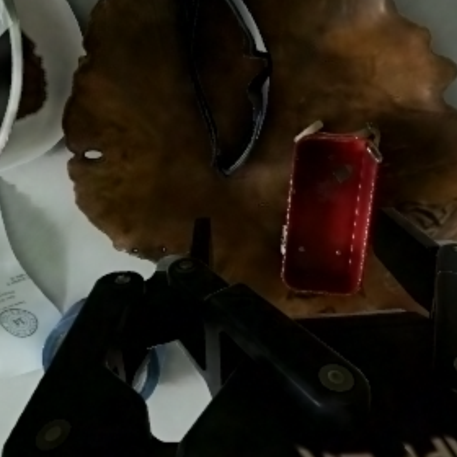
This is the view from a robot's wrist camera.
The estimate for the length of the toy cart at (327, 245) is 10.1 centimeters.
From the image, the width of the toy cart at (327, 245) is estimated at 4.9 centimeters.
